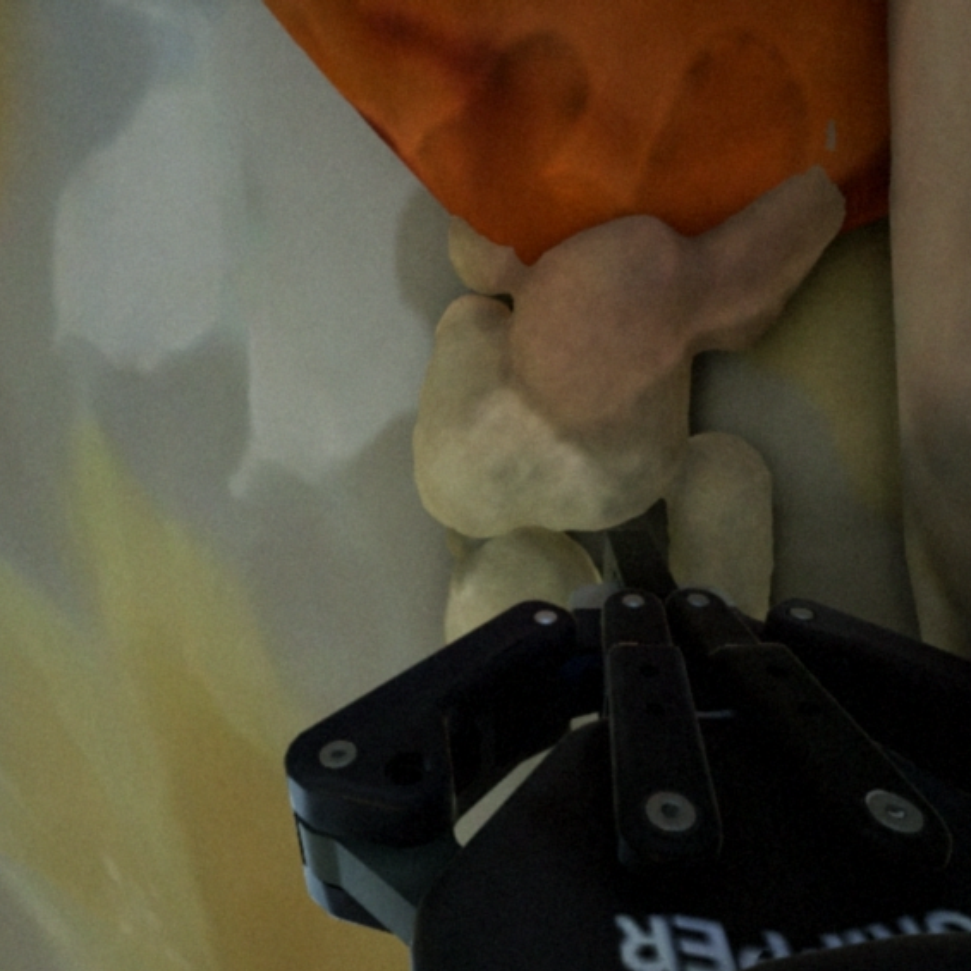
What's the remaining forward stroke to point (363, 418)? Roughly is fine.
8 cm.
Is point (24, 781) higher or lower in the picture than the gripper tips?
Lower.
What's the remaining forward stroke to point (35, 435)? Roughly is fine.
16 cm.
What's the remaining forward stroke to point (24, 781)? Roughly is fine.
12 cm.
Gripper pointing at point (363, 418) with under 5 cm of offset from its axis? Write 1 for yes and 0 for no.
0
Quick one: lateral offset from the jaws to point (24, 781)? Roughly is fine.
31 cm to the left.
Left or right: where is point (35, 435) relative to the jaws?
Left.
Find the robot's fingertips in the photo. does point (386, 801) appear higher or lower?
Lower.
